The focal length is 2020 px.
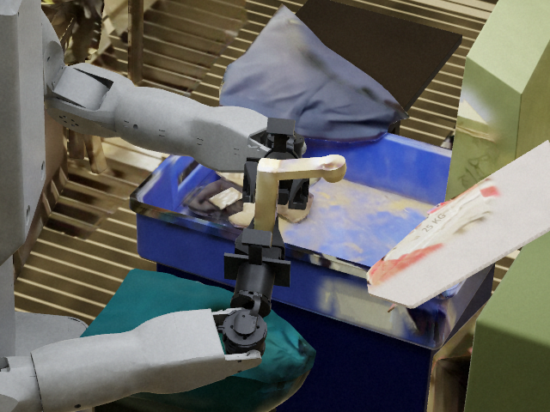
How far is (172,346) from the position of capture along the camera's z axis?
9.703 ft

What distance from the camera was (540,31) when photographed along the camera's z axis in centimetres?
337.0

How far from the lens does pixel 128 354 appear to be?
9.678 feet

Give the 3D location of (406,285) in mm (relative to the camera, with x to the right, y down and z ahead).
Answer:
(184, 112, 2831)

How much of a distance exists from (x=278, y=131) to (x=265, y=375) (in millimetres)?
384

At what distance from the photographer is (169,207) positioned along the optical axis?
3686mm

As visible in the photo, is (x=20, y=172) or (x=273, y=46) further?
(x=273, y=46)

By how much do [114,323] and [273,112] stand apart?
0.707 metres

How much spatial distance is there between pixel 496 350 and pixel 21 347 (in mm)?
1062

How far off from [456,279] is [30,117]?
698 mm

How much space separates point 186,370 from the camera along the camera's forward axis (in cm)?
296.1

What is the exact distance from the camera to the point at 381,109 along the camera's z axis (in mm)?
3735

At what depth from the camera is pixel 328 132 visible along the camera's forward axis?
373.8 cm

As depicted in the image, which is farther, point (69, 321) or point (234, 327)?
point (69, 321)

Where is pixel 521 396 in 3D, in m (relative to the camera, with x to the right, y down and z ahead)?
(0.345, 0.268, 2.827)

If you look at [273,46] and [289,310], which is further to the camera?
[273,46]

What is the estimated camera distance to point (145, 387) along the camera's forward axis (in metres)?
2.979
